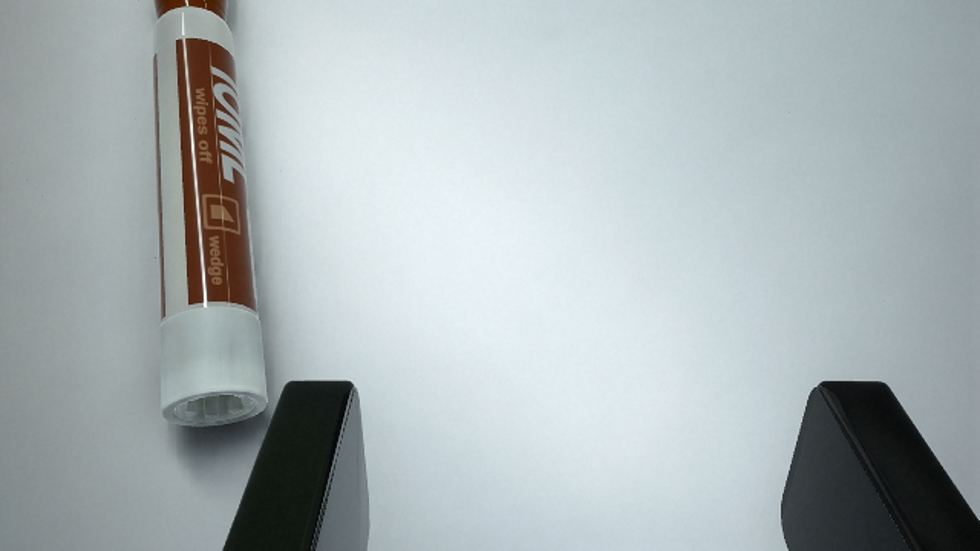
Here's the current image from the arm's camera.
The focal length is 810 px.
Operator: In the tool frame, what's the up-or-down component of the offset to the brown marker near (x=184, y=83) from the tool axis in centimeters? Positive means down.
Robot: -1.0
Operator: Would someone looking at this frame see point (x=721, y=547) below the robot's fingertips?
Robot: yes
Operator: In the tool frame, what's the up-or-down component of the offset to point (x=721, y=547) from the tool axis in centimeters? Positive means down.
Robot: +5.4
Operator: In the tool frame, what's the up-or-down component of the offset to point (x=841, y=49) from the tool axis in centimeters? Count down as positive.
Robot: -0.8
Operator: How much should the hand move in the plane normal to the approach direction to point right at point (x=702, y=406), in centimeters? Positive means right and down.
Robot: (+3.1, +4.0)
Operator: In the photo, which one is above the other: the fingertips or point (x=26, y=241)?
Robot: point (x=26, y=241)
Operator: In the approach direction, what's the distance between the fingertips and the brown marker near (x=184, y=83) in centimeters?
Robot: 9.7
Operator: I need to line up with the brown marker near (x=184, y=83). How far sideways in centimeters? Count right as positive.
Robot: -7.3
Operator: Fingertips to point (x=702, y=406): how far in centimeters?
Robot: 7.4
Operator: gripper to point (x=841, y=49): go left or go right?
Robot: right
